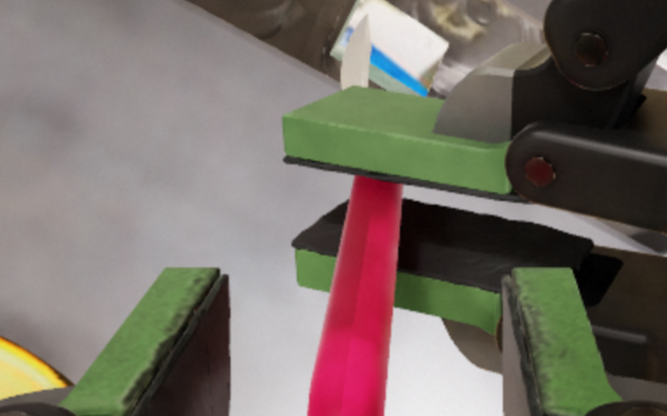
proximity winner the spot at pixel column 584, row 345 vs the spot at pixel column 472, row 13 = the spot at pixel column 584, row 345
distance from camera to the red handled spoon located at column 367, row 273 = 12.3 centimetres
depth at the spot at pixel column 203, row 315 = 10.7 centimetres
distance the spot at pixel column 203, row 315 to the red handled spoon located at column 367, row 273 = 2.5 centimetres
